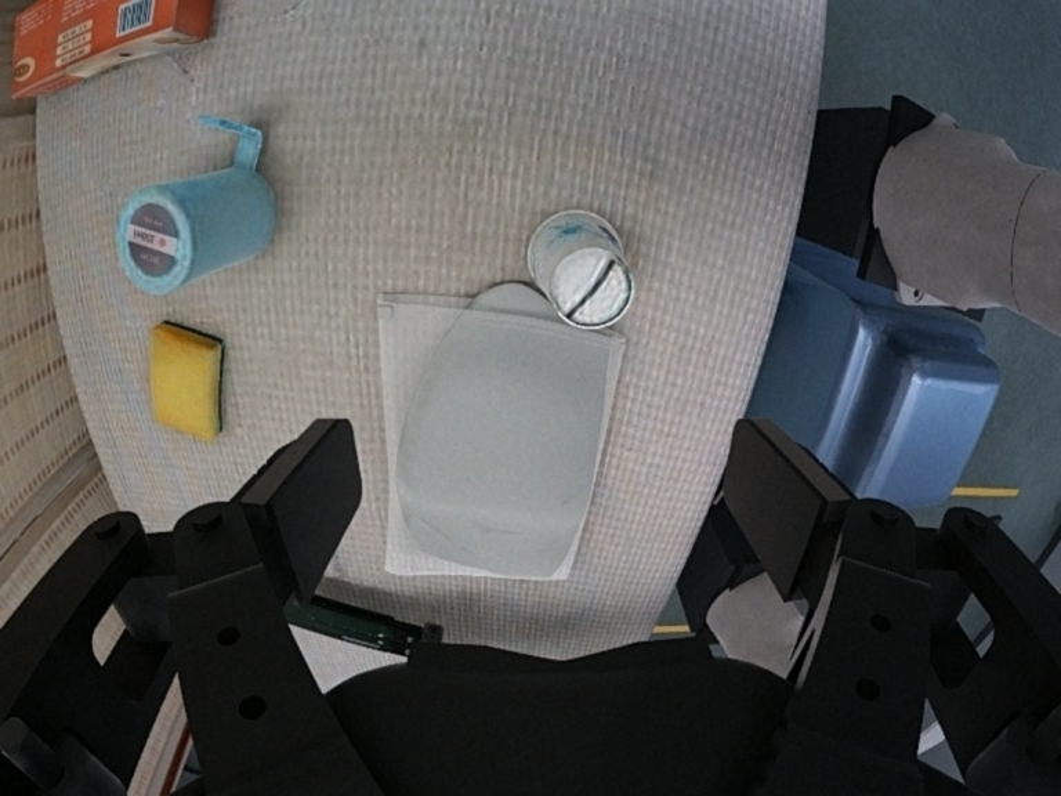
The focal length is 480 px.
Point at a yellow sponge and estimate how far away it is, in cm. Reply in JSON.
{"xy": [178, 405], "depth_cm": 34.8}
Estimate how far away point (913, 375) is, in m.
0.374
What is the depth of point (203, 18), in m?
0.213
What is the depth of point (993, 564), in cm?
4.2
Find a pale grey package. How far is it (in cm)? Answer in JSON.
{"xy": [464, 389], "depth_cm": 34.1}
